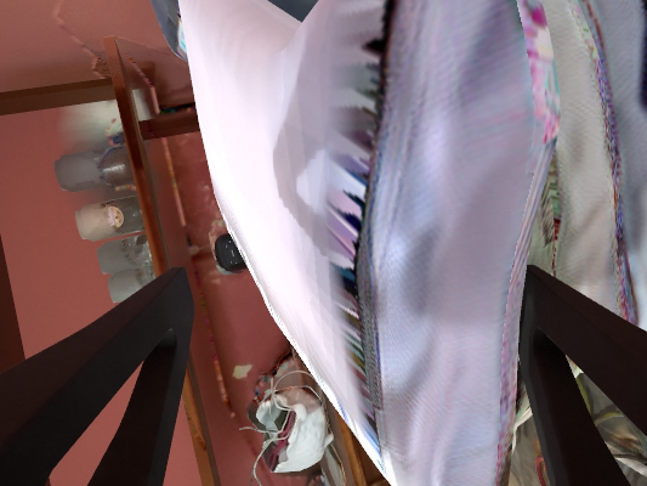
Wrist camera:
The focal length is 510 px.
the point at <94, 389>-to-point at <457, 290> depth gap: 1 inch.
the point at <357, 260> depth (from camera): 5 inches.
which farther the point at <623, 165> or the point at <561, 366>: The point at <623, 165>.
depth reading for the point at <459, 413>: 5 inches.
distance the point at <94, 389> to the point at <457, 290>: 3 inches.
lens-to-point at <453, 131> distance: 3 inches.
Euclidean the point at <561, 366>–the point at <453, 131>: 2 inches.
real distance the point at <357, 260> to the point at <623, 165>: 5 inches.
